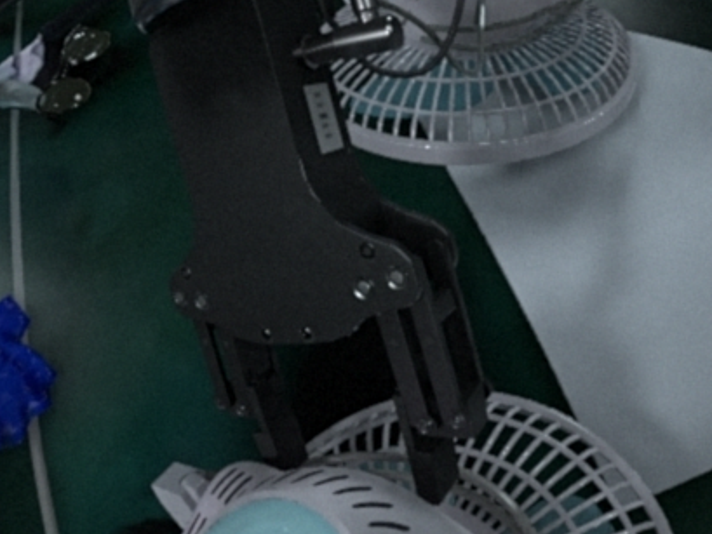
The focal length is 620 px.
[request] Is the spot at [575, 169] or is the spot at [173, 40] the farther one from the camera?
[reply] The spot at [575, 169].
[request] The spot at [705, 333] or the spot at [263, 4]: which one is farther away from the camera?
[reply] The spot at [705, 333].
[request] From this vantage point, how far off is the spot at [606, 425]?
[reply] 269 mm.
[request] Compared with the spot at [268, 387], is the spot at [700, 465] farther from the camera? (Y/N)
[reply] Y.
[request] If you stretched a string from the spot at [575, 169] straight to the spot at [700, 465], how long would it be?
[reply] 177 mm.
